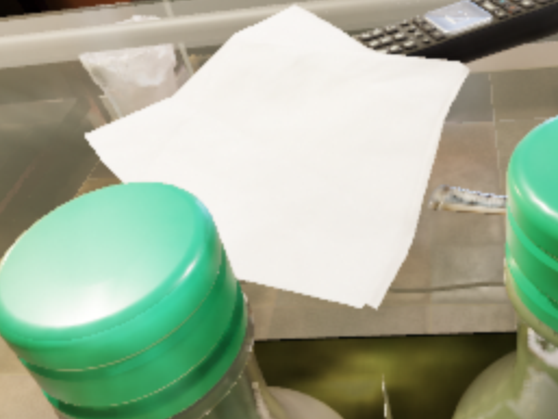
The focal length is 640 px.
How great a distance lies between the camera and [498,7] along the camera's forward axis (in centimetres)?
39.8

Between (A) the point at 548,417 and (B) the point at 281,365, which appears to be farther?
(B) the point at 281,365

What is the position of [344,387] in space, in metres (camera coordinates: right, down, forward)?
(0.014, 0.038, 0.140)

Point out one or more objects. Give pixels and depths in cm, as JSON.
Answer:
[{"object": "black remote control", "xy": [524, 20], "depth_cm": 38.6}, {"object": "white paper napkins", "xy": [296, 124], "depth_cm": 36.8}, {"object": "bottle", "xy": [98, 350], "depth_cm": 6.8}]

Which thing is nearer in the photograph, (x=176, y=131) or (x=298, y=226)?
(x=298, y=226)

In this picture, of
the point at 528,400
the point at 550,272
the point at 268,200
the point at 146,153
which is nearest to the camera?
the point at 550,272

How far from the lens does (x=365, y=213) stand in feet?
1.029

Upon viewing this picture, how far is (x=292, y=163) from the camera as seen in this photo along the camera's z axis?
35.7 cm

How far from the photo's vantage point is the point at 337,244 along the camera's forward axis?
30.3 centimetres

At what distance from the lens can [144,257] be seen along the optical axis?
72 mm

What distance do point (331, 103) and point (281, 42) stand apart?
0.079m

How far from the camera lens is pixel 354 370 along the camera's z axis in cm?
13.5

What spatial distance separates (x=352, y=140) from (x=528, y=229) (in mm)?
276

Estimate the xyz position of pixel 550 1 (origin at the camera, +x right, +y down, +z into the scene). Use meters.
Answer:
(0.174, -0.134, 0.388)

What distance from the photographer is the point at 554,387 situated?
8.2cm

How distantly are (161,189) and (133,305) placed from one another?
0.018m

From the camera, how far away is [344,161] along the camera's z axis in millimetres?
337
